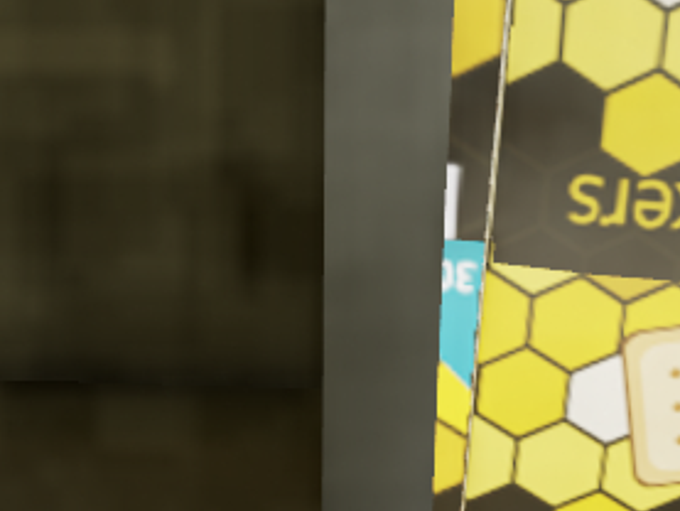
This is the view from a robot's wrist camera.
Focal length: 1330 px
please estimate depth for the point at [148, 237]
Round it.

Maybe 21 cm.

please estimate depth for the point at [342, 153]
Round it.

Maybe 9 cm.

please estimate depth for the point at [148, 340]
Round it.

Maybe 22 cm.

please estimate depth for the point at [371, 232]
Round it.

Maybe 9 cm.

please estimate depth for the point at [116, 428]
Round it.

Maybe 21 cm.

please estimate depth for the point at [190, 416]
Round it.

Maybe 21 cm.

